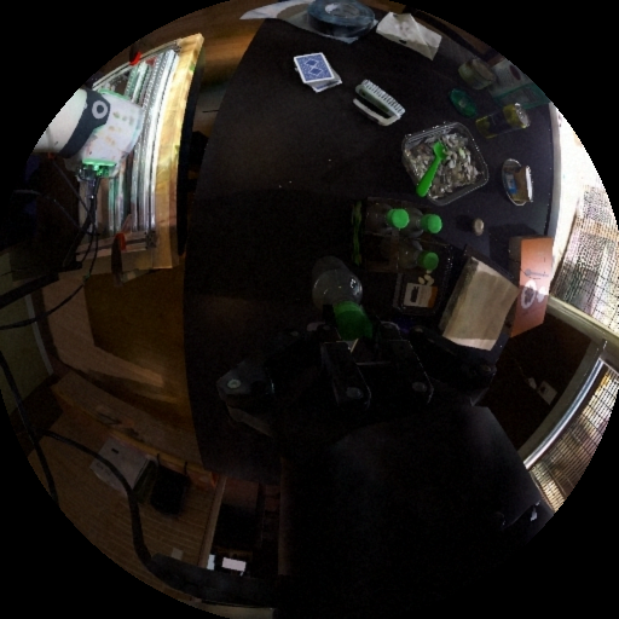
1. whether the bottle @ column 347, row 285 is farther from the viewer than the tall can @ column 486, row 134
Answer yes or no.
No.
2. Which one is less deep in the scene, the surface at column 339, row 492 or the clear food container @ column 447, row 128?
surface at column 339, row 492
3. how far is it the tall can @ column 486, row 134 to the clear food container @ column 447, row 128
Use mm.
168
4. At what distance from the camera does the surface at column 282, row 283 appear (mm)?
442
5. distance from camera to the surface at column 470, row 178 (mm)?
305
